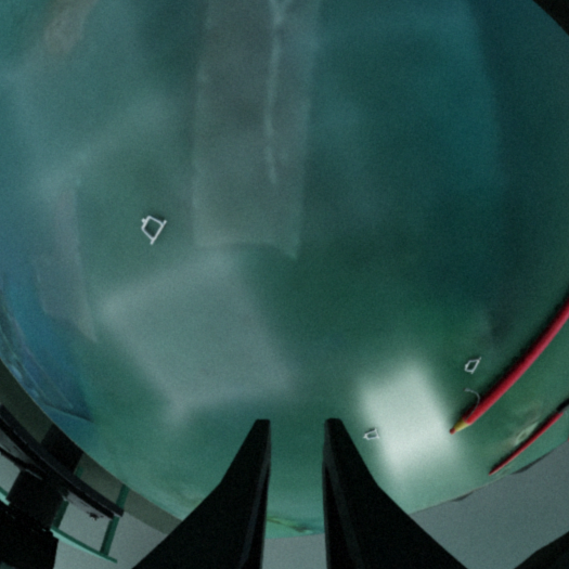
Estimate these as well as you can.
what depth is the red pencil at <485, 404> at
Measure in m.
Roughly 0.142m.
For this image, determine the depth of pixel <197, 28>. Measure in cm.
7.5cm or so.
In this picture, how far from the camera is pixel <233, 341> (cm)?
13.3cm or so.
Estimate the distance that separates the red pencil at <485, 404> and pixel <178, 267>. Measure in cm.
19.2cm or so.
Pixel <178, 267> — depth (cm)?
Around 11.7cm.
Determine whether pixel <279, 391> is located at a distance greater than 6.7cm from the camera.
Yes
